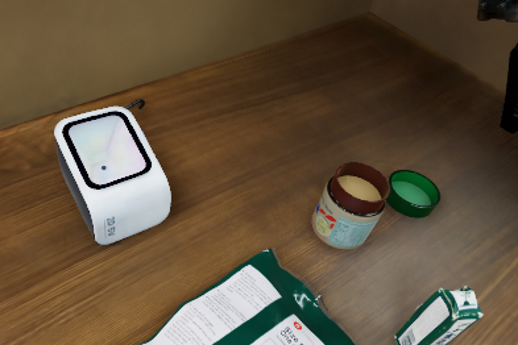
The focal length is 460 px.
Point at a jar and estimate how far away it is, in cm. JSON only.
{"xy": [364, 192], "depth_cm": 50.1}
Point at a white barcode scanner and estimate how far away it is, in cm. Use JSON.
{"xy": [103, 169], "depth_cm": 50.7}
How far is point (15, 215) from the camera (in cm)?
49.6
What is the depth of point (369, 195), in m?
0.50
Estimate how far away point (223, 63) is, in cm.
76.9
